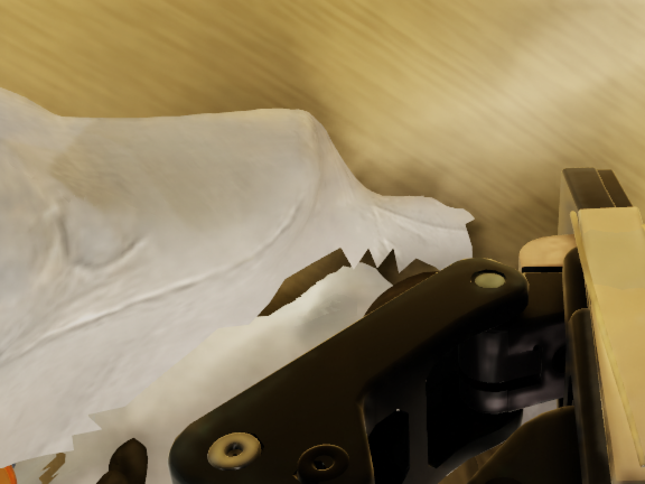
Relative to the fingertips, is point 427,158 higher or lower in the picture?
higher

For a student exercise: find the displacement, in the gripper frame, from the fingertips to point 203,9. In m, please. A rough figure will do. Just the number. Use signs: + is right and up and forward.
-0.09, 0.03, 0.06

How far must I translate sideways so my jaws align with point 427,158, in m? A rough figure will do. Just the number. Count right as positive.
-0.03

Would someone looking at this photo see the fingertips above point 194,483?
yes

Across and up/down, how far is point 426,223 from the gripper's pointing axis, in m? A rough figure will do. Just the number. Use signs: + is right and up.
-0.03, -0.02

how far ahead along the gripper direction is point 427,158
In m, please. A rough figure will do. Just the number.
0.06

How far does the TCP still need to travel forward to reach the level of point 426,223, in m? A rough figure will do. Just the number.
0.04

